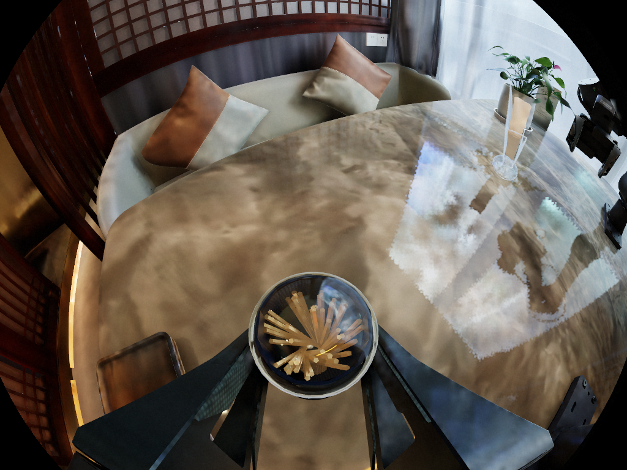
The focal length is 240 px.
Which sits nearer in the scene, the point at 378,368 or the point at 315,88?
the point at 378,368

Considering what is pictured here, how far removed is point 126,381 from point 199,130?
85.8cm

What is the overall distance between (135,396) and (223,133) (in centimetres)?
89.4

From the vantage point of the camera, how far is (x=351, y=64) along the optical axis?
3.021ft

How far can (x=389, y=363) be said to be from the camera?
0.191ft

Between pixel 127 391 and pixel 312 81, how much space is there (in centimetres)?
120.9

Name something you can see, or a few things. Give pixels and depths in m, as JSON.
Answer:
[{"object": "potted plant", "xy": [520, 90], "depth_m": 0.461}, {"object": "clear napkin holder", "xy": [515, 143], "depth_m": 0.292}]

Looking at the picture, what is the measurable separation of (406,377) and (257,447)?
0.062 meters

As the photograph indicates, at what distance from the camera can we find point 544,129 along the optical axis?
0.564 metres

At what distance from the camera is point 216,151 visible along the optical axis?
2.757 ft

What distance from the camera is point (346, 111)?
3.453 feet

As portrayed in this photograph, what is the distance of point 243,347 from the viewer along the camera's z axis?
0.223 feet

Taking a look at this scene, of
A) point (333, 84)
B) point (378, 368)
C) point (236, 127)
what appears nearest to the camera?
point (378, 368)

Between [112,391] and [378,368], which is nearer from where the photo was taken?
[378,368]

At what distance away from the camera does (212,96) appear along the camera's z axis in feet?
2.480

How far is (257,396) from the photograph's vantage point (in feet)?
0.248

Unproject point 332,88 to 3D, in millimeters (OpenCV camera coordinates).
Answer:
(87, -684, 959)

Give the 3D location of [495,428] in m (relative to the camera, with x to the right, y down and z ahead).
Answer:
(0.034, 0.037, 0.024)
